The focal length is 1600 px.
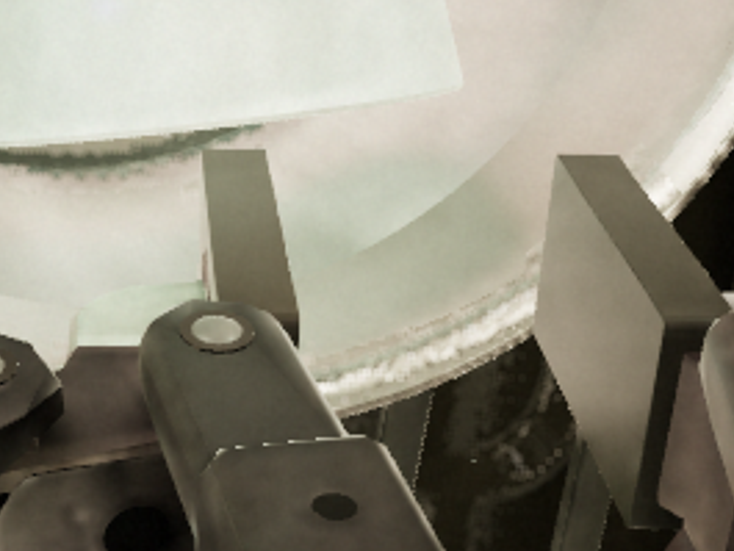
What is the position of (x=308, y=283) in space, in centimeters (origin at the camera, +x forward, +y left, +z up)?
(27.1, 1.0, -0.1)

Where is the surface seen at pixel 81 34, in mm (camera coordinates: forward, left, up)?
(220, 40, 34)

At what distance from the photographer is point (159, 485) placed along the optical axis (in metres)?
0.121

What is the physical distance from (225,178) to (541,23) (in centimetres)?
14.6

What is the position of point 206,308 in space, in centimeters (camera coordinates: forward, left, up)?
(12.7, 1.3, -0.3)

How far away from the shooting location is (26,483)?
115 mm

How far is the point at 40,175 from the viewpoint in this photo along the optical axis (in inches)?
11.82

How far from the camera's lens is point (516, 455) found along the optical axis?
1.359 feet

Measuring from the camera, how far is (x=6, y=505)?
0.115 meters

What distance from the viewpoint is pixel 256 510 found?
0.316ft

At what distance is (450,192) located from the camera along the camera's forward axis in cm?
28.1

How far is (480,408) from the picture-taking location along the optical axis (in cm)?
41.1

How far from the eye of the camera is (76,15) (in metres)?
0.220
